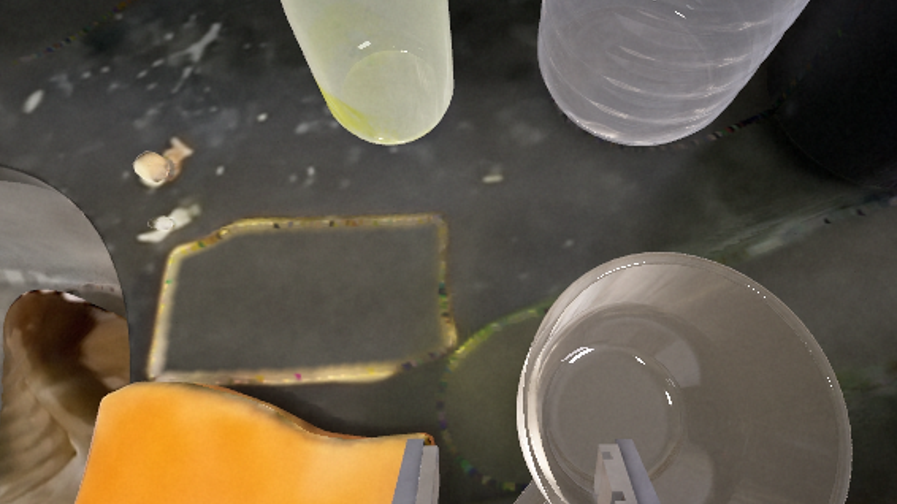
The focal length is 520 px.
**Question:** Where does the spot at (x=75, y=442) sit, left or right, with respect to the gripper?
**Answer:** left

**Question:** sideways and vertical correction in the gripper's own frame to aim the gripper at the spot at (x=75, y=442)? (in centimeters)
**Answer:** 25.5 cm to the left, 14.8 cm down

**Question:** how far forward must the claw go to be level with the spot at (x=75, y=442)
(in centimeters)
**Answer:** 16.0 cm

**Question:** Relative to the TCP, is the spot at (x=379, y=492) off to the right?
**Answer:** nope

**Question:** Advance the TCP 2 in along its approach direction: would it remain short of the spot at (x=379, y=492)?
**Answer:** nope

